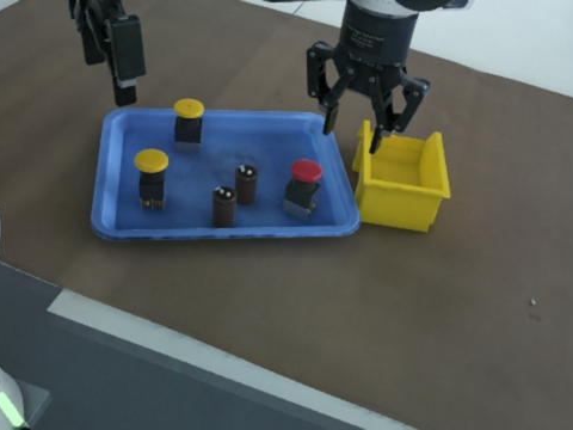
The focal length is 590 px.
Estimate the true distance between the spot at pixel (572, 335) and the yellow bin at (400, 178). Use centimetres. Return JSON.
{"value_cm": 31.4}
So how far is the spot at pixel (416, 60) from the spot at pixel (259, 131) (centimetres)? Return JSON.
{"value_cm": 41.9}
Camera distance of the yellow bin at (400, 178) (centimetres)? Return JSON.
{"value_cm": 86.9}
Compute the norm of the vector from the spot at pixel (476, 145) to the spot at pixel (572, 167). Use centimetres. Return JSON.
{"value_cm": 15.8}
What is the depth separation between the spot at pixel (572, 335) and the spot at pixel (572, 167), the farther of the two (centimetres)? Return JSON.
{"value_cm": 25.3}
